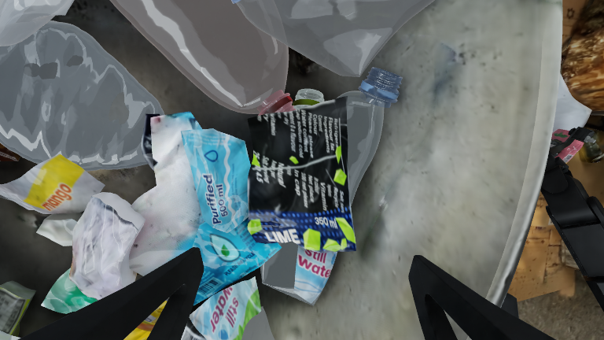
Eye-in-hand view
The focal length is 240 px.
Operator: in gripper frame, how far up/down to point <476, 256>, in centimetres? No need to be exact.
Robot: Down 2 centimeters
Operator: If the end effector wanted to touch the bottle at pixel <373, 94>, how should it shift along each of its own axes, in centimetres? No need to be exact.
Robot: Right 5 centimeters; up 6 centimeters; forward 11 centimeters
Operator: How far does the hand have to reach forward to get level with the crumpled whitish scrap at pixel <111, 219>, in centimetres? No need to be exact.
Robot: 5 centimeters
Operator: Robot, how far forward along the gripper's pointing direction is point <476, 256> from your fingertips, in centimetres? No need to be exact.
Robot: 3 centimeters
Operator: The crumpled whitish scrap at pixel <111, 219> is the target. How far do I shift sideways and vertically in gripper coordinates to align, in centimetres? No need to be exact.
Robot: Left 14 centimeters; down 2 centimeters
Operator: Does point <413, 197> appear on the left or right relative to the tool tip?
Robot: Right
